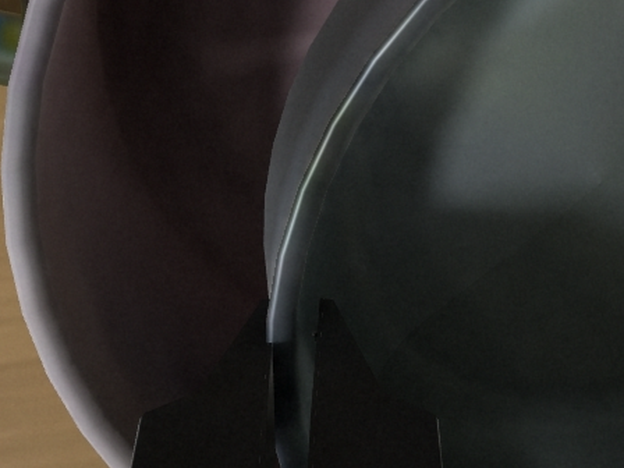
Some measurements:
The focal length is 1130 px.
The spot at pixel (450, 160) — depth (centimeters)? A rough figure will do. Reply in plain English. Seen from the camera, the spot at pixel (450, 160) lies at a depth of 19cm.
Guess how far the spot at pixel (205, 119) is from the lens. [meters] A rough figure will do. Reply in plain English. The spot at pixel (205, 119) is at a depth of 0.25m.
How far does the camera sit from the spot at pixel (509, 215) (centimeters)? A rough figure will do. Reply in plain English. The spot at pixel (509, 215) is at a depth of 19cm.
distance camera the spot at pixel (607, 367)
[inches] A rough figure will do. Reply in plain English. The camera is separated from the spot at pixel (607, 367) by 8in.
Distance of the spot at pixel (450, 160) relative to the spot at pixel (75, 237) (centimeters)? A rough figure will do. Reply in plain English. In the real scene, the spot at pixel (75, 237) and the spot at pixel (450, 160) are separated by 6cm, point to point.
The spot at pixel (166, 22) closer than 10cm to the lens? no
